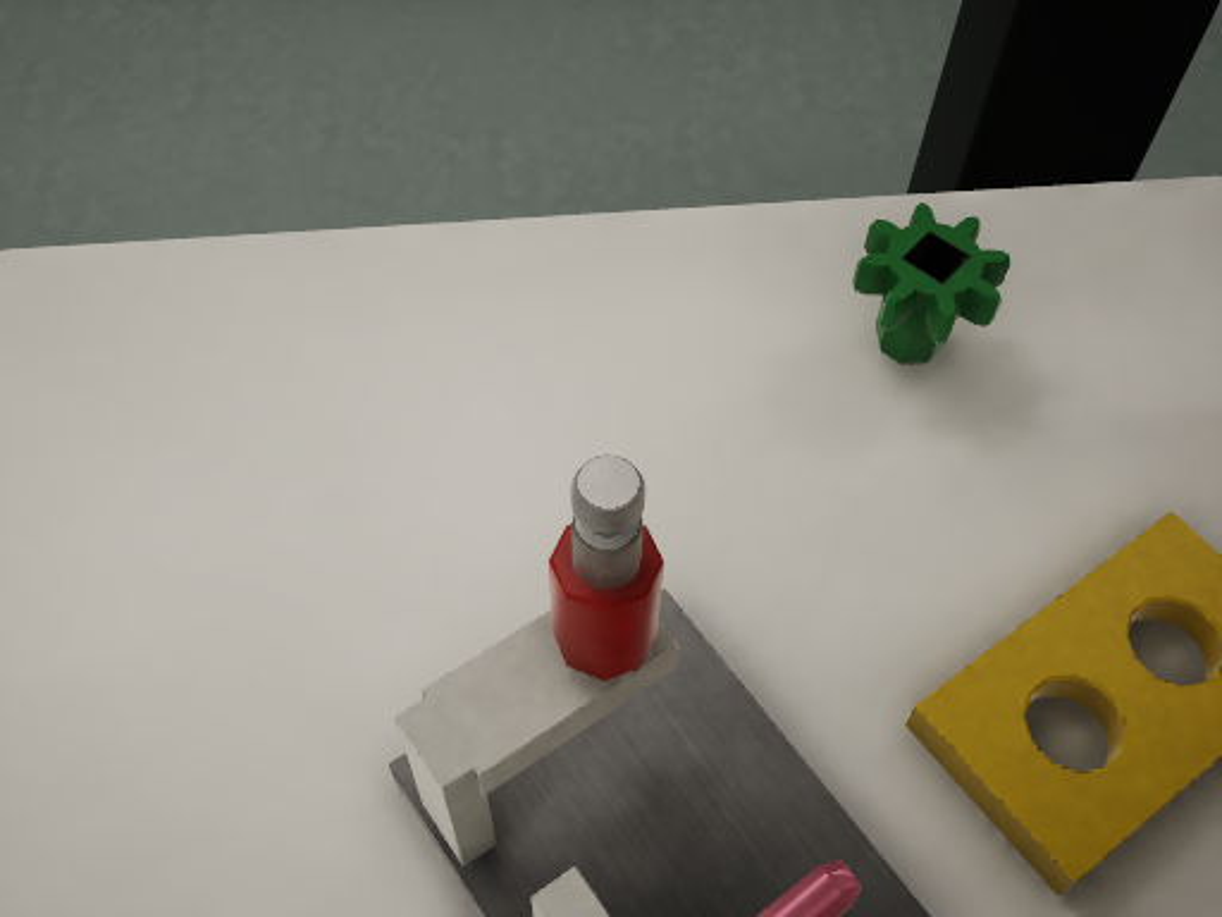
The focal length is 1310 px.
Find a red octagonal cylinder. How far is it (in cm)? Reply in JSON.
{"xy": [600, 559], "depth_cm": 25.4}
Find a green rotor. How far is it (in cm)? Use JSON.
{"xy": [910, 325], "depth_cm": 41.3}
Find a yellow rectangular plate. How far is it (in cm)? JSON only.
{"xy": [1108, 798], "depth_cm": 33.9}
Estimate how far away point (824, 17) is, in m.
1.658
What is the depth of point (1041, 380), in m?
0.430
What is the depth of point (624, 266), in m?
0.453
